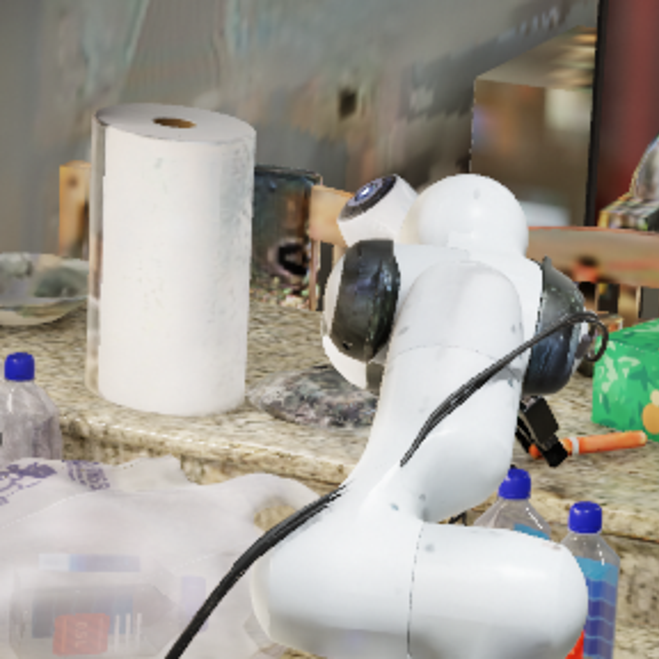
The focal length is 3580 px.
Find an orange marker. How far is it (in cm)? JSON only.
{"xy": [625, 440], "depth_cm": 362.1}
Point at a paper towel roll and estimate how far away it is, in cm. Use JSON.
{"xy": [175, 159], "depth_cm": 356.8}
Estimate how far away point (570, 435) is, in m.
3.67
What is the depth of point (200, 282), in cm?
360.2
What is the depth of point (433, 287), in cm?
283.9
